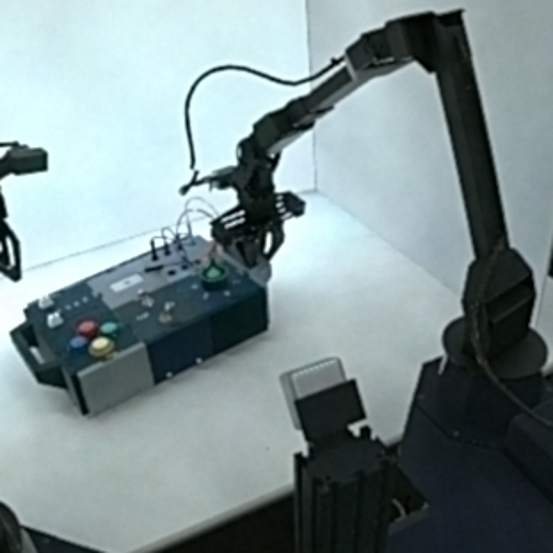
The estimated depth of the task board box @ (79, 328) from the camera is 92.5 centimetres.
From pixel (114, 432) to the task board box @ (79, 328) it is 15.9 centimetres.
Relative to the camera, pixel (488, 331) sits at a depth of 66.8 centimetres.
From the viewpoint of this photo, pixel (114, 432) is 87.0 centimetres away.
Judging by eye, pixel (237, 294) is 98.3 centimetres from the camera.
In terms of distance to the camera, between pixel (429, 338) and pixel (79, 381) the larger belongs to pixel (429, 338).
In the real scene, pixel (79, 381) and pixel (429, 338) are separated by 52.3 centimetres, point to point.
The vector from pixel (237, 294) to pixel (493, 196) has a length of 43.3 centimetres.
